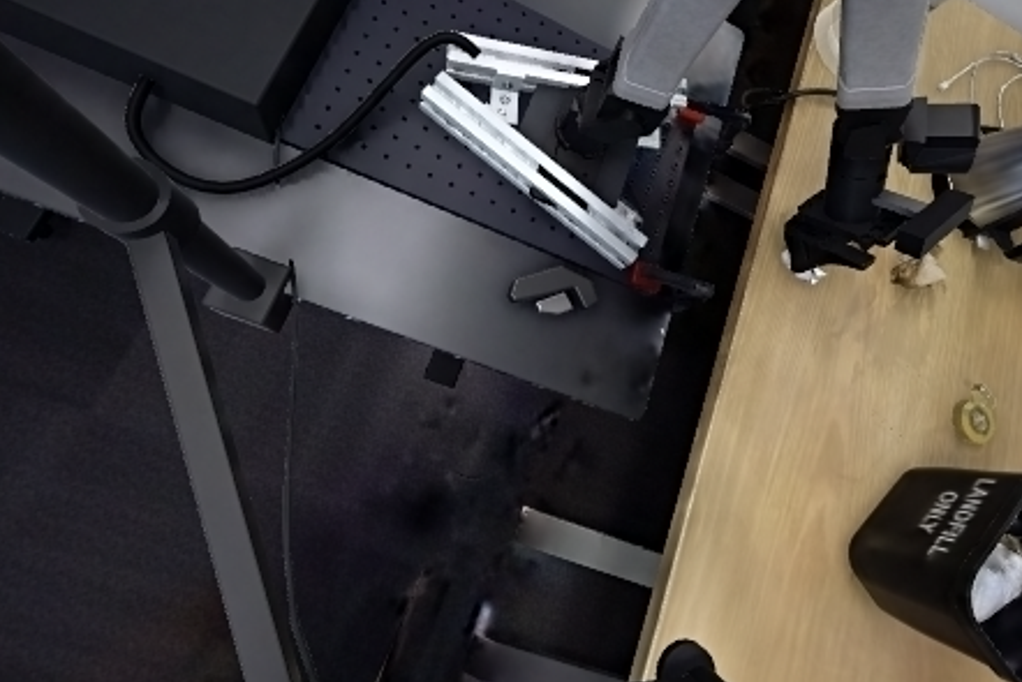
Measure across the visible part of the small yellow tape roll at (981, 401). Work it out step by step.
True span ~ 8.0 cm
Edges: (970, 441), (975, 383)
Span in the image = sqrt((975 - 970)**2 + (441 - 383)**2) = 58 px
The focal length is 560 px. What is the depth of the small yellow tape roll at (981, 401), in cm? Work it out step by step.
Distance = focal length * true span / span in the image = 560 * 8.0 / 58 = 77.2 cm
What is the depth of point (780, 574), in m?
0.630
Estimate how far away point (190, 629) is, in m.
1.079
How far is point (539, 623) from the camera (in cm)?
125.8
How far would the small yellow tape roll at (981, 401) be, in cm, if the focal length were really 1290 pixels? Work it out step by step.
Distance = focal length * true span / span in the image = 1290 * 8.0 / 58 = 177.9 cm
